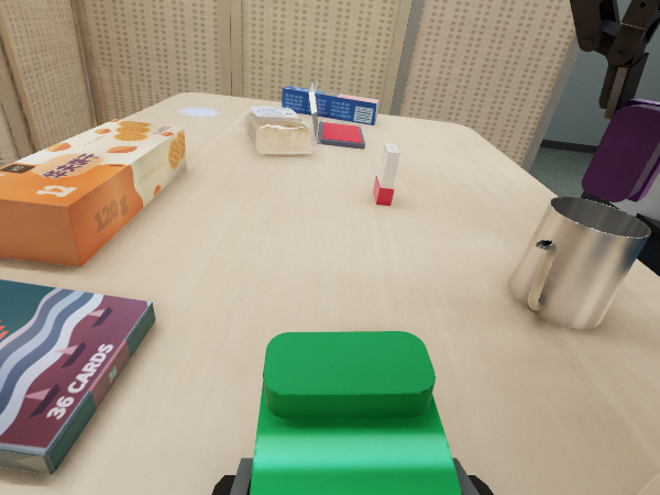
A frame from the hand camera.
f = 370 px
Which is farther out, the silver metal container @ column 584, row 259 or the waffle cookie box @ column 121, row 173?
the waffle cookie box
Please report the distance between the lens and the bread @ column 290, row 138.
532mm
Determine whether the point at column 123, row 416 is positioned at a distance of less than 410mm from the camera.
yes
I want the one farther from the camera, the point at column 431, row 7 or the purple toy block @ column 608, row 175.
the point at column 431, row 7
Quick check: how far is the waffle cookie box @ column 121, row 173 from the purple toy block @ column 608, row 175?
372mm
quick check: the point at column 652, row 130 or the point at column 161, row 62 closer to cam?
the point at column 652, row 130
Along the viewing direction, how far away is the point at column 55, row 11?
940mm
